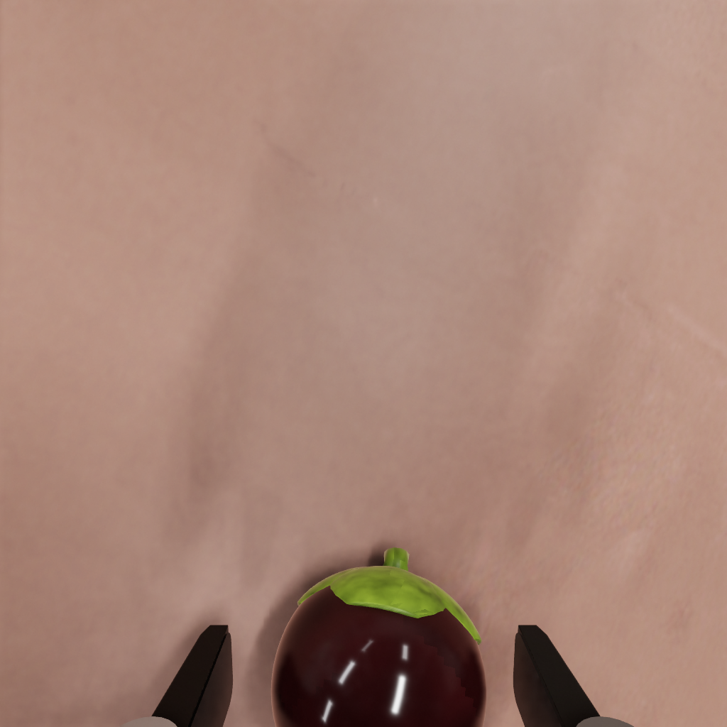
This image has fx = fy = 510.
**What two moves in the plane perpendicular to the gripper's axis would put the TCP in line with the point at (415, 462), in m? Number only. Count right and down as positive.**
(0.015, -0.046)

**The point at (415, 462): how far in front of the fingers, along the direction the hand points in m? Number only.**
0.026

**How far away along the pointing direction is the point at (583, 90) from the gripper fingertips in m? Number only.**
0.049

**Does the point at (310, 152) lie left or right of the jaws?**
left

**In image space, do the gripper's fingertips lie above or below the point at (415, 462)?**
below

